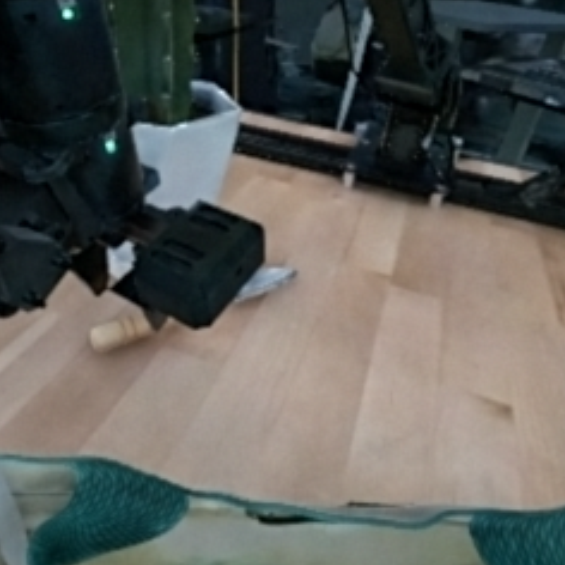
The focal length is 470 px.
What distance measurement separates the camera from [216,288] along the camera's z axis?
202 millimetres

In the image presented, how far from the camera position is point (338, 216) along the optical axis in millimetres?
522

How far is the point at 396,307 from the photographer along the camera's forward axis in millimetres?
407

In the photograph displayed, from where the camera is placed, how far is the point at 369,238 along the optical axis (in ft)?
1.617

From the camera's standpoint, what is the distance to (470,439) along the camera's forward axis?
31.4 centimetres

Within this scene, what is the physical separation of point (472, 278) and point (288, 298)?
0.184 metres

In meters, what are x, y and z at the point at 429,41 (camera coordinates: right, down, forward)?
(0.146, -0.250, 0.463)

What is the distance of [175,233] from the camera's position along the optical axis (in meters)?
0.215

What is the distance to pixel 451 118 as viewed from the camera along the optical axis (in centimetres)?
54.3

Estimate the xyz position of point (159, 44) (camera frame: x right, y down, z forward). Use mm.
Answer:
(-87, -169, 302)

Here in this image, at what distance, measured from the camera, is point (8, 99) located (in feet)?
0.548

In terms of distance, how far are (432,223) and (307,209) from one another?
0.140 m

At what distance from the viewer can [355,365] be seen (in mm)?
348

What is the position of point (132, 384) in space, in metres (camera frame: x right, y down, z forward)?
(-0.099, 0.061, 0.305)
